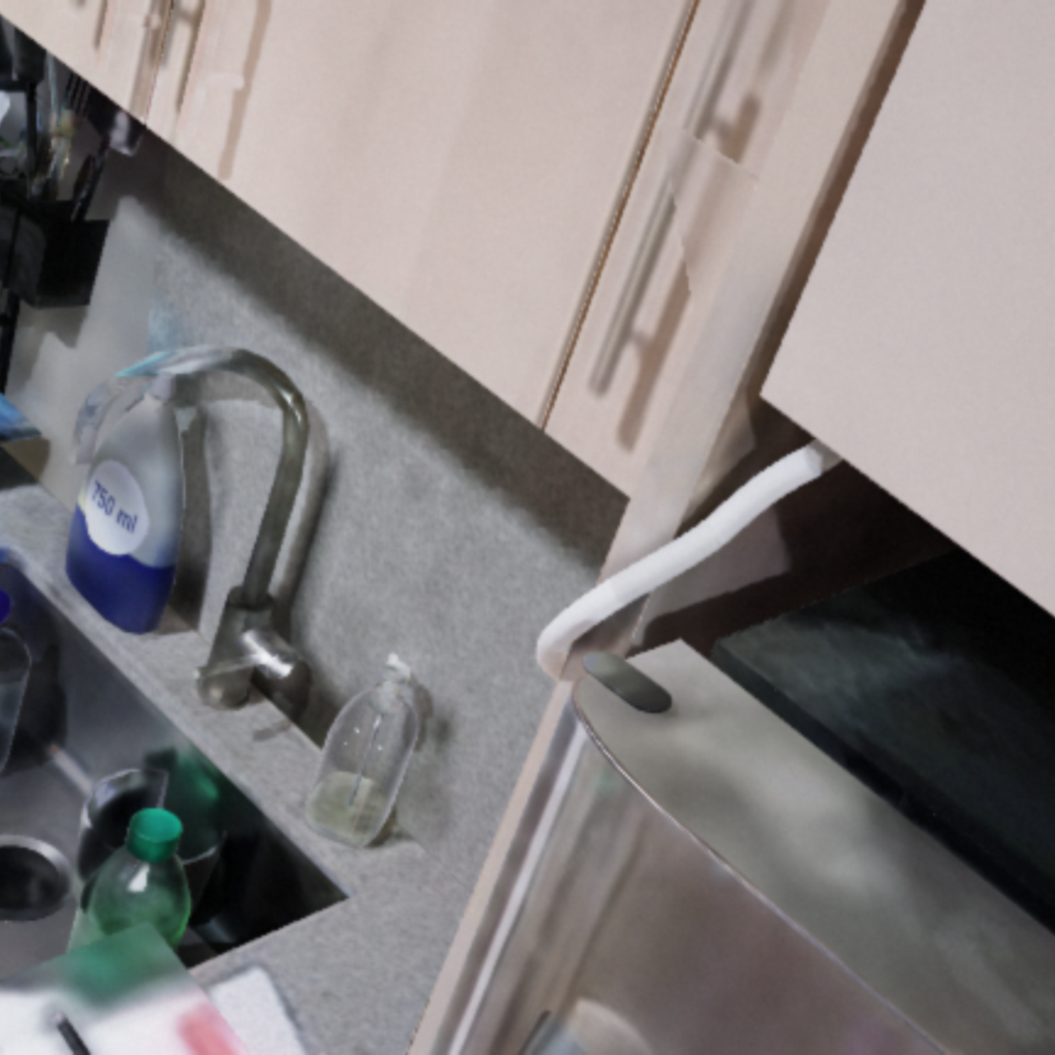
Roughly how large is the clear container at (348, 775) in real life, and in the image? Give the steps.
Physical size ≈ 17.5 cm
Opposite edges: (334, 842), (399, 662)
Apparent size = sqrt((399 - 334)^2 + (842 - 662)^2) = 191 px
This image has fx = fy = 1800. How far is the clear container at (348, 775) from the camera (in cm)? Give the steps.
Distance from the camera = focal length * physical size / apparent size = 1800 * 17.5 / 191 = 164.9 cm
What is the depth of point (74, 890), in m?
1.67
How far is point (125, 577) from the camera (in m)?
1.72
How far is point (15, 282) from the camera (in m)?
1.77
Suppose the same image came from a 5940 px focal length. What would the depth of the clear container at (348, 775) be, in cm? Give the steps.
Distance from the camera = focal length * physical size / apparent size = 5940 * 17.5 / 191 = 544.2 cm
